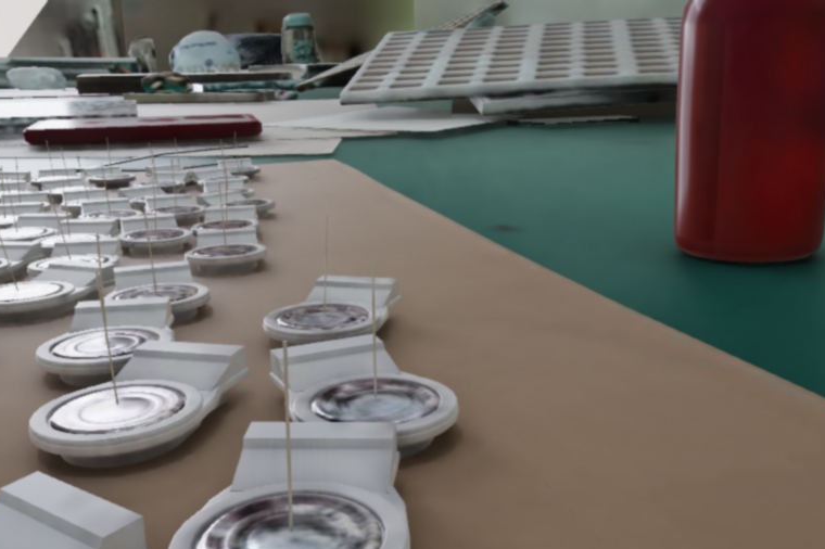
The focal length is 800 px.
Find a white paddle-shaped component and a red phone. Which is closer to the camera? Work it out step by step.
White paddle-shaped component: at (144, 392), depth ≈ 10.6 cm
Red phone: at (130, 128), depth ≈ 56.2 cm
Depths: 10.6 < 56.2
Answer: white paddle-shaped component
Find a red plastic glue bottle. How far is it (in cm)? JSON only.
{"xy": [753, 52], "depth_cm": 19.0}
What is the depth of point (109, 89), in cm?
122.4
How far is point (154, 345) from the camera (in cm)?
11.7
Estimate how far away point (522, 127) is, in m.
0.673
